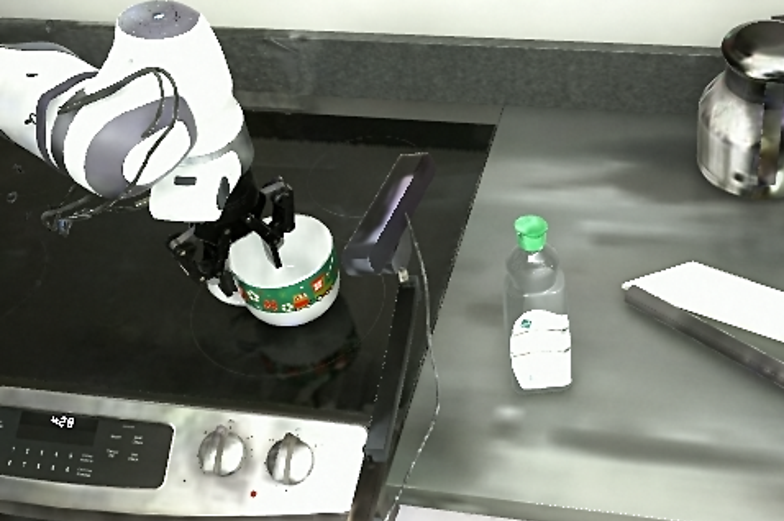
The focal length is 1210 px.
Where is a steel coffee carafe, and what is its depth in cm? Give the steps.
Position in the image: (737, 153)
Endpoints: (763, 20), (763, 199)
Size in pixels = 199 - 20 = 179 px
Actual size ≈ 22.1 cm
Distance from the camera = focal length × actual size / size in pixels = 1210 × 22.1 / 179 = 149.4 cm
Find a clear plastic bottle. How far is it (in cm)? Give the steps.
Position in the image: (527, 338)
Endpoints: (503, 320), (569, 316)
Size in pixels = √((569 - 503)² + (320 - 316)²) = 66 px
Actual size ≈ 6.8 cm
Distance from the camera = focal length × actual size / size in pixels = 1210 × 6.8 / 66 = 124.7 cm
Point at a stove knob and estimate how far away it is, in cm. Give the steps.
Position in the image: (222, 446)
Endpoints: (203, 471), (239, 435)
Size in pixels = √((239 - 203)² + (471 - 435)²) = 51 px
Actual size ≈ 5.4 cm
Distance from the camera = focal length × actual size / size in pixels = 1210 × 5.4 / 51 = 128.1 cm
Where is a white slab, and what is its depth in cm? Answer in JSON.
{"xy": [711, 284], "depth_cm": 140.9}
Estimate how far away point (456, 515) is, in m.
1.335
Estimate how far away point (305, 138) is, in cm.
167.4
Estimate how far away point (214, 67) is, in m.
1.085
